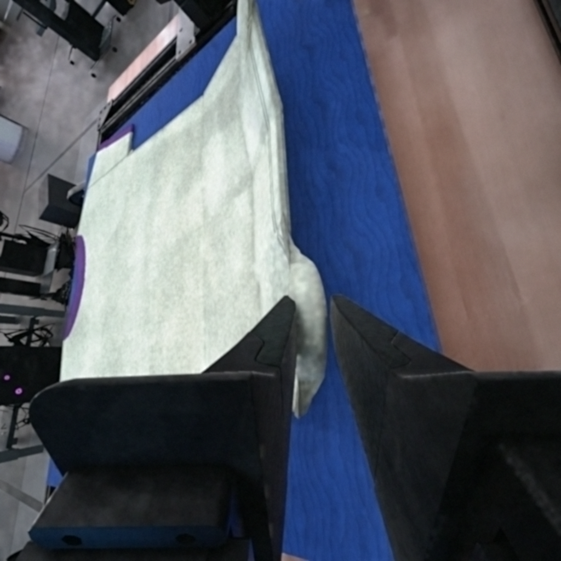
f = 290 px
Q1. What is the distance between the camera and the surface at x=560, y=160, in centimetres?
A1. Around 20 centimetres.

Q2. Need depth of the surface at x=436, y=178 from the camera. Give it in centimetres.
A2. Looks like 25 centimetres.

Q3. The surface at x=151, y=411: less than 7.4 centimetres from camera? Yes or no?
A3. Yes.

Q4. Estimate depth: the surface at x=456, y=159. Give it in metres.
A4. It's 0.24 metres away.

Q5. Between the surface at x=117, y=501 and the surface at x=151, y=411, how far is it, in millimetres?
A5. Around 12 millimetres.

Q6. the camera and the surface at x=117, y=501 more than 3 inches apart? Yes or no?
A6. No.

